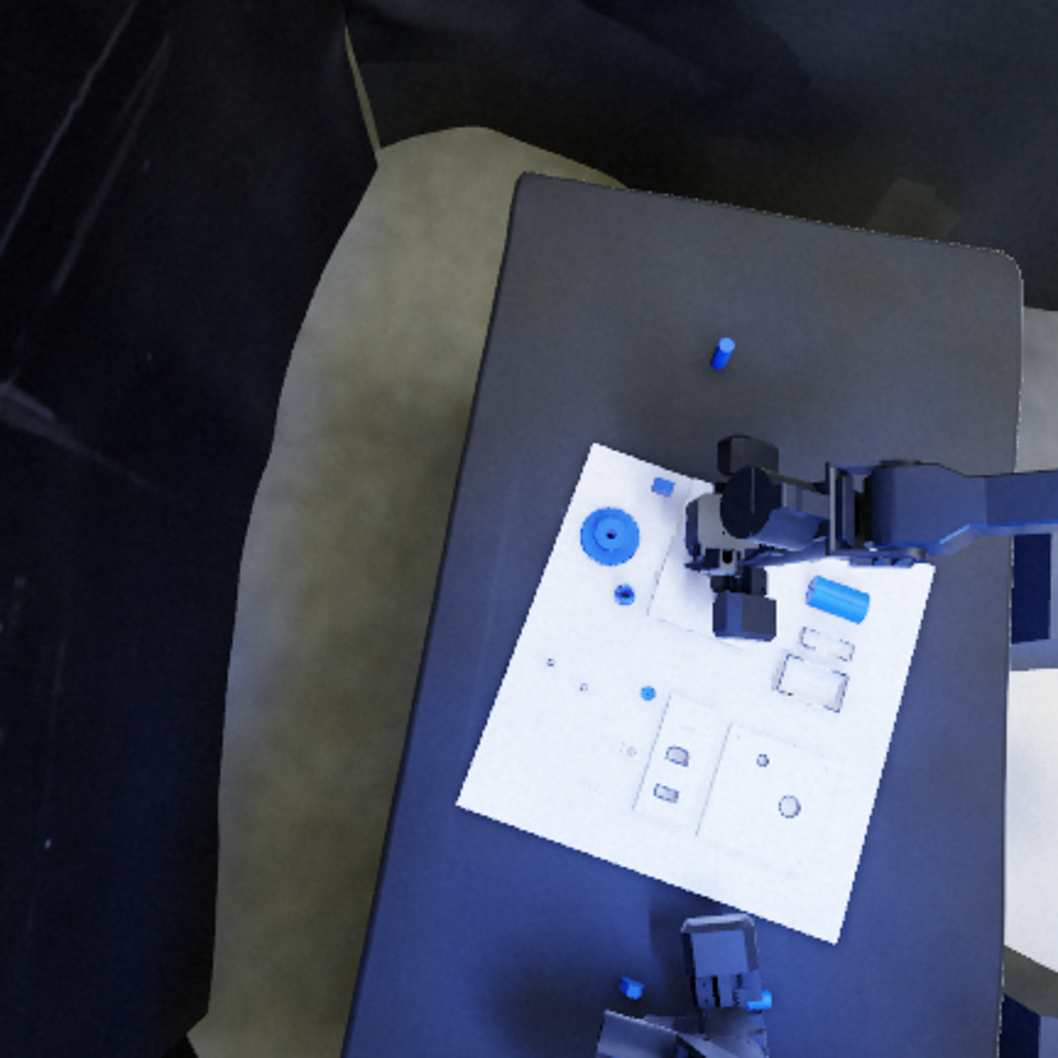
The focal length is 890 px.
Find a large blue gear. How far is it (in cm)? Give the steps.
Position in the image: (603, 527)
Endpoints: (580, 537), (641, 537)
Size in the image = 641 - 580 = 61 px
Real size ≈ 6.3 cm
Distance from the camera = focal length * real size / size in the image = 890 * 6.3 / 61 = 91.9 cm
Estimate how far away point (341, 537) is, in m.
1.640
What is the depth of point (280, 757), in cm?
154.0
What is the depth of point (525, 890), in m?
0.834
